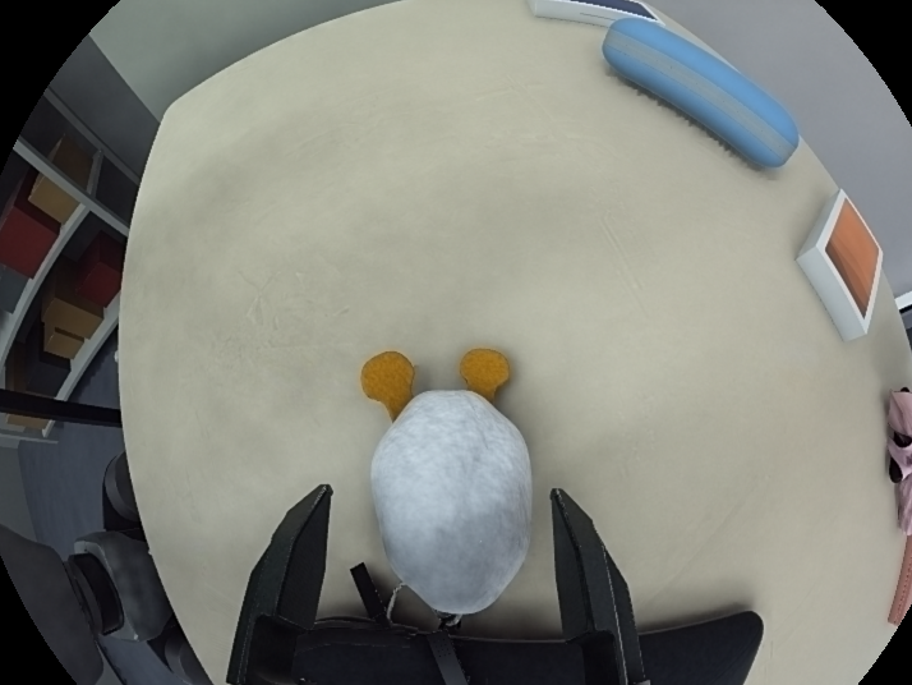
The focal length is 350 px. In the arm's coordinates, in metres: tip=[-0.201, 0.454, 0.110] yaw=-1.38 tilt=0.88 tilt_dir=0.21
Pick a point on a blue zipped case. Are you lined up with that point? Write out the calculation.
Blue zipped case: pixel (646, 64)
Where the gripper would land if it went straight down: (449, 477)
Error right in the image ≈ 0.160 m
Error up in the image ≈ 0.307 m
Image right, in the arm's axes = (cos(yaw), sin(yaw)) = (cos(-1.38), sin(-1.38)) = (0.190, -0.982)
Image up, in the arm's axes = (-sin(yaw), cos(yaw)) = (0.982, 0.190)
Move = error right × image right + error up × image up = 0.160 × (0.190, -0.982) + 0.307 × (0.982, 0.190) = (0.332, -0.099) m
New position = tip + move = (-0.201, 0.454) + (0.332, -0.099) = (0.131, 0.355) m
Distance to move = √(0.332² + (-0.099)²) = 0.346 m
Lined up (within 0.02 m)? 0.346 ≥ 0.02, so no
